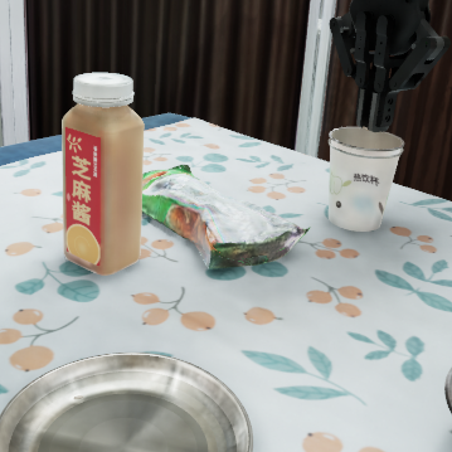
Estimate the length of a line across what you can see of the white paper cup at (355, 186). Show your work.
Real span ≈ 5.8 cm
Edges: (328, 183), (390, 190)
Span in pixels = √((390 − 328)² + (190 − 183)²) = 62 px
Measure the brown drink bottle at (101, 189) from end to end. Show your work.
Real span ≈ 13.5 cm
Edges: (99, 274), (103, 107)
Span in pixels = √((103 − 99)² + (274 − 107)²) = 167 px
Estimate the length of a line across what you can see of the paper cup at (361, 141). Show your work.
Real span ≈ 6.8 cm
Edges: (328, 136), (401, 147)
Span in pixels = √((401 − 328)² + (147 − 136)²) = 74 px
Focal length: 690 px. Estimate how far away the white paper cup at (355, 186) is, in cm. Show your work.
Distance from the camera = focal length × real span ÷ span in pixels = 690 × 5.8 ÷ 62 = 64.5 cm
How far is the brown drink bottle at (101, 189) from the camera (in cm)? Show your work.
Distance from the camera = focal length × real span ÷ span in pixels = 690 × 13.5 ÷ 167 = 55.8 cm
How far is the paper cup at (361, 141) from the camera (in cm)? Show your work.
Distance from the camera = focal length × real span ÷ span in pixels = 690 × 6.8 ÷ 74 = 63.4 cm
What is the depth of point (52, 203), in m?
0.685
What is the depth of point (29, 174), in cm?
75.7
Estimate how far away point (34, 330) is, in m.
0.477
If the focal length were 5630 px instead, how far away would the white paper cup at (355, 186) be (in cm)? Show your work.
Distance from the camera = focal length × real span ÷ span in pixels = 5630 × 5.8 ÷ 62 = 526.7 cm
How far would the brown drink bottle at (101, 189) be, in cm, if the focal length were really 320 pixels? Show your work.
Distance from the camera = focal length × real span ÷ span in pixels = 320 × 13.5 ÷ 167 = 25.9 cm
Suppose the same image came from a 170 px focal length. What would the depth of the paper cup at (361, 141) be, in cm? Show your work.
Distance from the camera = focal length × real span ÷ span in pixels = 170 × 6.8 ÷ 74 = 15.6 cm
